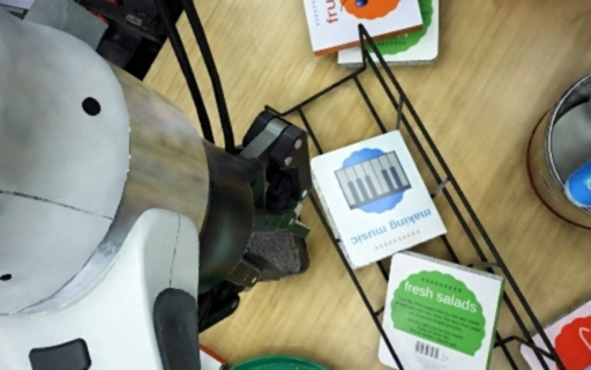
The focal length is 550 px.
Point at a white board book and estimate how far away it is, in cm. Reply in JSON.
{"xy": [369, 224], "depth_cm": 45.7}
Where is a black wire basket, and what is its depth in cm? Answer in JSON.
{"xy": [360, 30], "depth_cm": 42.0}
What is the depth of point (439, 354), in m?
0.441
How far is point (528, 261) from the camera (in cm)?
46.6
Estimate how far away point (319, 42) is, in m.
0.500
